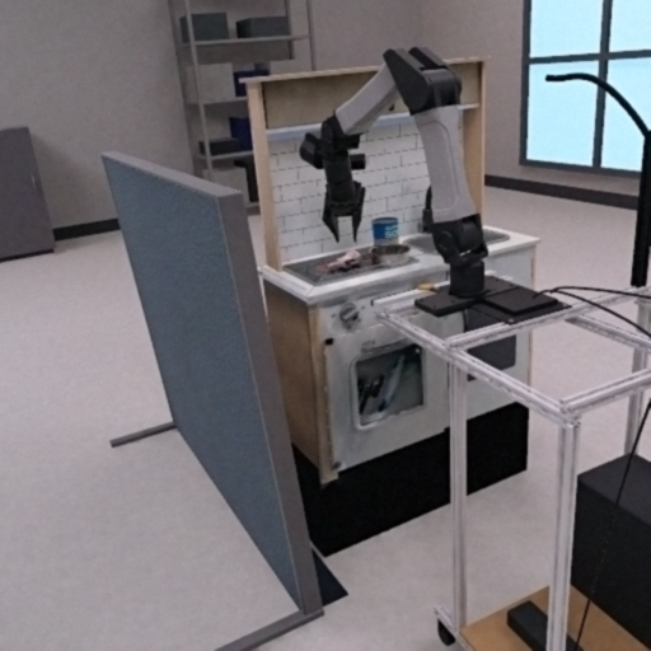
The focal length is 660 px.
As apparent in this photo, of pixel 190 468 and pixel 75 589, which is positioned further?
pixel 190 468

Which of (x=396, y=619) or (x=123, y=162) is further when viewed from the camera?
(x=123, y=162)

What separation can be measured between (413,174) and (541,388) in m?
1.015

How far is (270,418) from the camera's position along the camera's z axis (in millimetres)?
1242

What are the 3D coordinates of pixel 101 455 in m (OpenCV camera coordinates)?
(-0.733, 0.425, 2.158)

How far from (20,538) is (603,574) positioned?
1.459 metres

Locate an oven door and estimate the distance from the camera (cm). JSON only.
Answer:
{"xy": [369, 385], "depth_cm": 152.9}

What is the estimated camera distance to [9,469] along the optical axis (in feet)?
6.965

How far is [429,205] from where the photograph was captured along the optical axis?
1.749 m

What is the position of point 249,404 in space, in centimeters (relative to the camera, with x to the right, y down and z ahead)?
(-14.9, 15.7, 130.6)

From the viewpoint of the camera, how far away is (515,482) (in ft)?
6.056

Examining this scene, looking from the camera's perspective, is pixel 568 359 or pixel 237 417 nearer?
pixel 237 417

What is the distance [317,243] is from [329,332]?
0.320 meters

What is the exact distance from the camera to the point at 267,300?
1633mm

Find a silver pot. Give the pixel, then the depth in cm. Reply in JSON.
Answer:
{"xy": [383, 253], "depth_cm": 158.9}

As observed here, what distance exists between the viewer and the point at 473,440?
1.751 metres

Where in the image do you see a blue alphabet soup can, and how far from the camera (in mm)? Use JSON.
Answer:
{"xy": [385, 233], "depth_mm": 1582}

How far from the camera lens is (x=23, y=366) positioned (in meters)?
2.910

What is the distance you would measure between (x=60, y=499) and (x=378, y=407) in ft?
3.398

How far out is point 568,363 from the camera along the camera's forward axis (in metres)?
2.513
